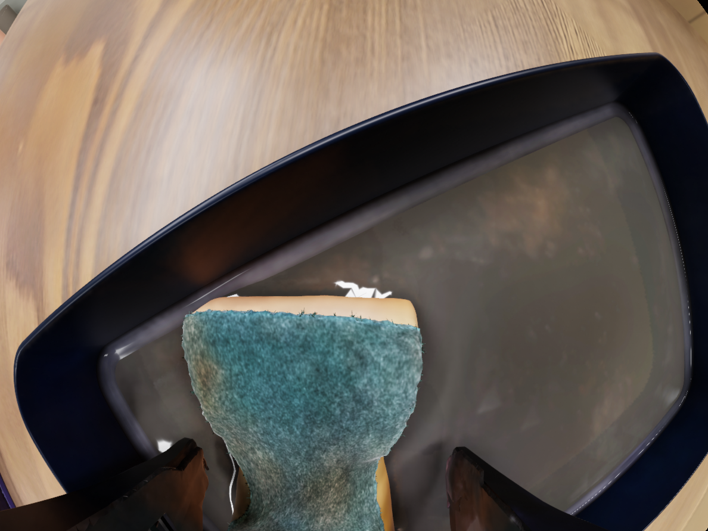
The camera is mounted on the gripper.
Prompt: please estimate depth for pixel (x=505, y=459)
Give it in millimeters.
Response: I'd estimate 86 mm.

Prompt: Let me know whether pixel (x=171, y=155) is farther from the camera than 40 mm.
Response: yes

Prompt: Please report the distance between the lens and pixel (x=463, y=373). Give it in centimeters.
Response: 8.5 cm, roughly.

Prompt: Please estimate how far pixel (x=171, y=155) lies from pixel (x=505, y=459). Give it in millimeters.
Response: Roughly 161 mm in a straight line.

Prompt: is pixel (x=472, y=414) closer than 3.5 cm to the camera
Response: no

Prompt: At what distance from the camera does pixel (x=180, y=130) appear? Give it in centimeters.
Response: 9.0 cm, roughly.

